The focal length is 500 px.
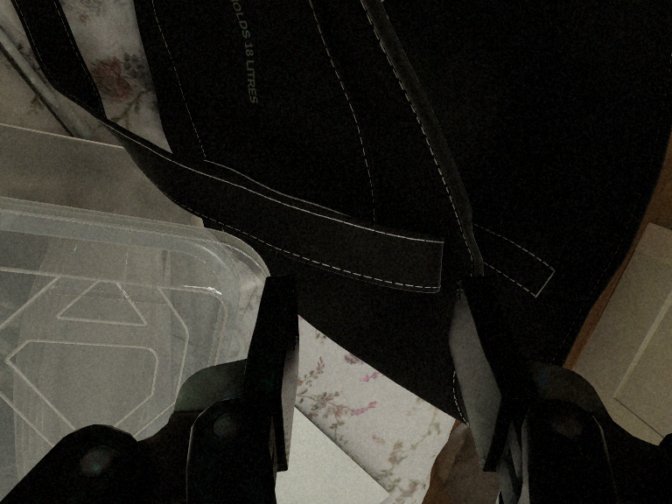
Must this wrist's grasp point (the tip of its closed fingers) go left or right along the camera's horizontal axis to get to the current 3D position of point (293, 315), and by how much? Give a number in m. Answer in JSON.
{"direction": "left", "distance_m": 0.019}

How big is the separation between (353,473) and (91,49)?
0.596 m

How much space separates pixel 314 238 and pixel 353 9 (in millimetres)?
105

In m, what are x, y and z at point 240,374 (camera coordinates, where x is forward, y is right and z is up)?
(0.094, -0.018, -0.023)

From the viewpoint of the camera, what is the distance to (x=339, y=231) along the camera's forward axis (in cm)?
24.6

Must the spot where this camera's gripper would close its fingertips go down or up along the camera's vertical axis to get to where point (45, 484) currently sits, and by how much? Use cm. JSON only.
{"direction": "down", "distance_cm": 1.9}

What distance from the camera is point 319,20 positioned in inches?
9.97

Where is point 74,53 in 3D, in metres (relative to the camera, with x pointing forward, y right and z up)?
(0.374, -0.196, 0.149)

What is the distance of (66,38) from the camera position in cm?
37.3

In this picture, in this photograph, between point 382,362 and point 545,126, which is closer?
point 382,362

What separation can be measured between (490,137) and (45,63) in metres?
0.359

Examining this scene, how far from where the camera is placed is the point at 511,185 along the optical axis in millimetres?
417

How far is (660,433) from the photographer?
5.299ft

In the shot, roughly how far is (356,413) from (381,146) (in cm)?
46.3

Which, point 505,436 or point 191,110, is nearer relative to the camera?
point 505,436

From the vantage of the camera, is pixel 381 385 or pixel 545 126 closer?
pixel 545 126

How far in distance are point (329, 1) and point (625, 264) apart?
1.908 meters

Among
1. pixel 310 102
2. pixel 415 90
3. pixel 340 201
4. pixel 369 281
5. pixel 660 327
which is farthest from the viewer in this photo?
pixel 660 327

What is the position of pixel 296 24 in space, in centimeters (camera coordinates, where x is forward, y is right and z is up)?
(27.8, -2.2, 12.7)

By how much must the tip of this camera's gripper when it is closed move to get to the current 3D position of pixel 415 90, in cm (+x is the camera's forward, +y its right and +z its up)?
(6.4, 2.0, 7.4)

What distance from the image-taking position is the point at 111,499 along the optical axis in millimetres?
69

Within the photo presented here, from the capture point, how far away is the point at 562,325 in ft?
1.121

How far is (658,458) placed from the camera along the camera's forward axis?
0.075 metres

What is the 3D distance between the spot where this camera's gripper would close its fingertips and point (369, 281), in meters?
0.130

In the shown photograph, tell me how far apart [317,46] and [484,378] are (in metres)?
0.226

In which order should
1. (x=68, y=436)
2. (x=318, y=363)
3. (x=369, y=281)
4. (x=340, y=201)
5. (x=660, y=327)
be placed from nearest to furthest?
1. (x=68, y=436)
2. (x=369, y=281)
3. (x=340, y=201)
4. (x=318, y=363)
5. (x=660, y=327)

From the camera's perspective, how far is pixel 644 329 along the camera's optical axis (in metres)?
1.712
